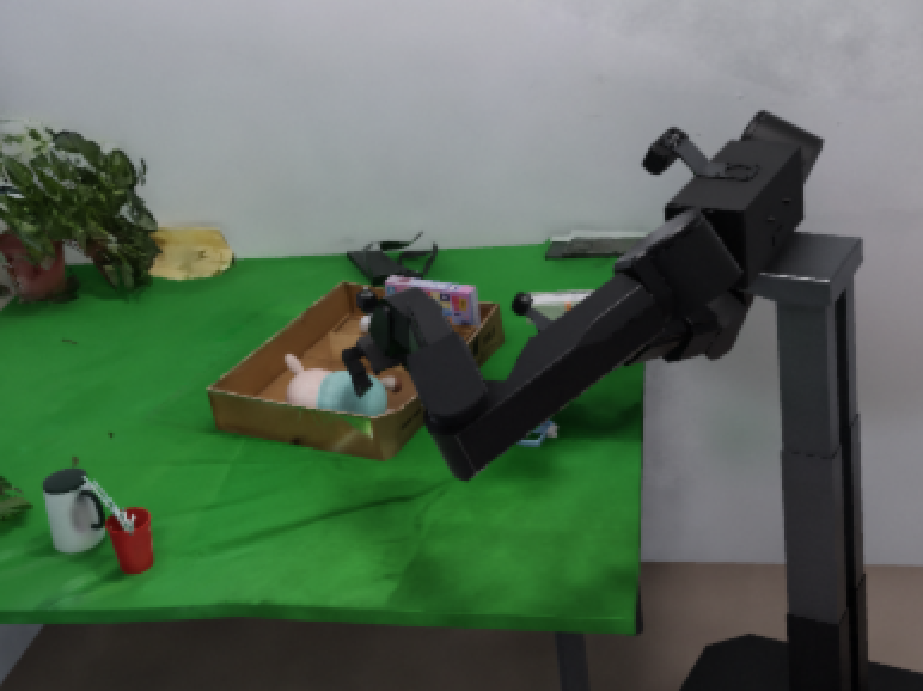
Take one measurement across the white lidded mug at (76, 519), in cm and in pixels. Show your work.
Actual size ≈ 13.0 cm
Opposite edges: (67, 469), (83, 551)
Size in the image = sqrt((83 - 67)^2 + (551 - 469)^2) = 84 px
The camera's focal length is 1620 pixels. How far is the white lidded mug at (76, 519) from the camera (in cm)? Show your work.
Depth = focal length * actual size / size in the image = 1620 * 13.0 / 84 = 250.7 cm
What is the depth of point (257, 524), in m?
2.527
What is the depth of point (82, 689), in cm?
349.1
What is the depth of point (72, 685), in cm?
351.1
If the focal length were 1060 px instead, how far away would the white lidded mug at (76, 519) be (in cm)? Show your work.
Depth = focal length * actual size / size in the image = 1060 * 13.0 / 84 = 164.0 cm
